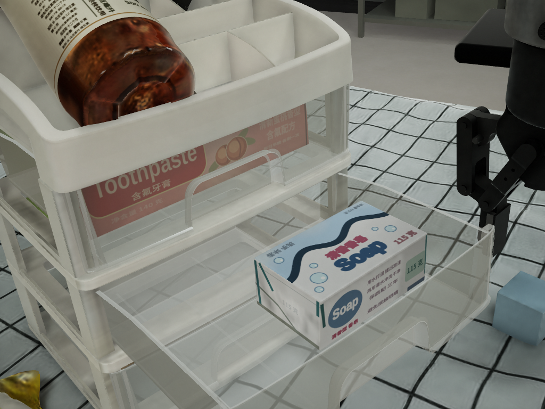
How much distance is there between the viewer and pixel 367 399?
429mm

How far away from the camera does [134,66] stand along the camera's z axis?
0.310 metres

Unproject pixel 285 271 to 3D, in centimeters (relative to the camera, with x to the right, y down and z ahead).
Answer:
(0.8, 4.0, 37.8)

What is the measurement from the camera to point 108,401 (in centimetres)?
40.1

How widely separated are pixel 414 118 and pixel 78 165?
571 millimetres

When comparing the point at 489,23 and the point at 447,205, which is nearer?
the point at 447,205

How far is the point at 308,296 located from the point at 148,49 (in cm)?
15.9

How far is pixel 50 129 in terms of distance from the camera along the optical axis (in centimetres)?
31.1

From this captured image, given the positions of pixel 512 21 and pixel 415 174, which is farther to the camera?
pixel 415 174

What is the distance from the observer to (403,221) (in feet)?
1.369

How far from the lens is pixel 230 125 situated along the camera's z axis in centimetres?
36.8

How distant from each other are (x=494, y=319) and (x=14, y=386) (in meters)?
0.345

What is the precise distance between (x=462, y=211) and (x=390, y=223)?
0.765 ft

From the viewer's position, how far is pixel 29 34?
13.39 inches

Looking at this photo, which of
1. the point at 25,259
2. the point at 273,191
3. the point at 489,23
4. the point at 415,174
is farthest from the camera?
the point at 489,23

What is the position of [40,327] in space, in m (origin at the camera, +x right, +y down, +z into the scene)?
(-0.178, 0.094, 0.489)

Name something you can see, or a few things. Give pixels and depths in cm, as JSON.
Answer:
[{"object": "light blue cube", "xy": [511, 309], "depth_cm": 46.2}]

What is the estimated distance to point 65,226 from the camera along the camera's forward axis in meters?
0.335
